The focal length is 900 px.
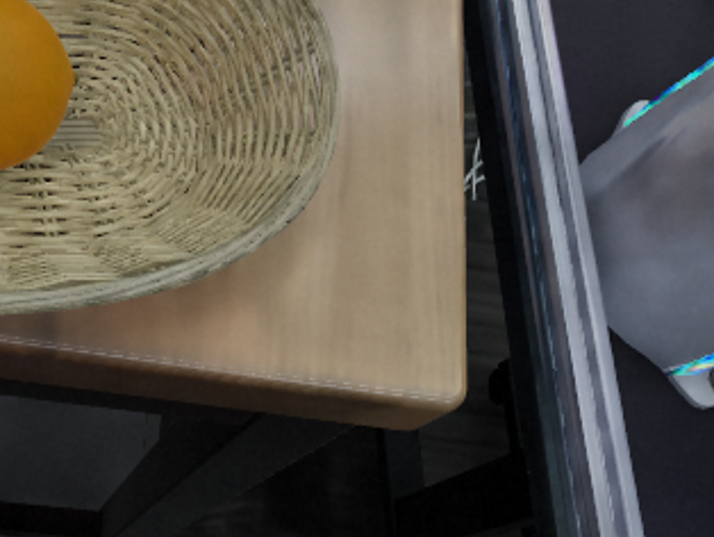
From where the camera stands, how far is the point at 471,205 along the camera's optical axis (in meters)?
1.70

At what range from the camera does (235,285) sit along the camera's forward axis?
13.03 inches

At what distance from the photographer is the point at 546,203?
1.642 feet

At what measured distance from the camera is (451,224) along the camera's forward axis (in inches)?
14.91

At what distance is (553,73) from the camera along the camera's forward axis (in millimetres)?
540

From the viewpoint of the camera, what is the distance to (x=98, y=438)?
4.149 feet

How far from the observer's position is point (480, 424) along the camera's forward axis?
1525 millimetres

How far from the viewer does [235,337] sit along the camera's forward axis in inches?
12.70

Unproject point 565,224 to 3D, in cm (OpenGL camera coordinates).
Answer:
(10.8, 2.0, -50.9)

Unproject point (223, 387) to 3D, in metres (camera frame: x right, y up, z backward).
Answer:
(-0.049, -0.044, -0.325)

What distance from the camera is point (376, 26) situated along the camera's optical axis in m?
0.40

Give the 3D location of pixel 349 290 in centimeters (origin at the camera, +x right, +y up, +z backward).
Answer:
(-0.4, -0.9, -34.9)
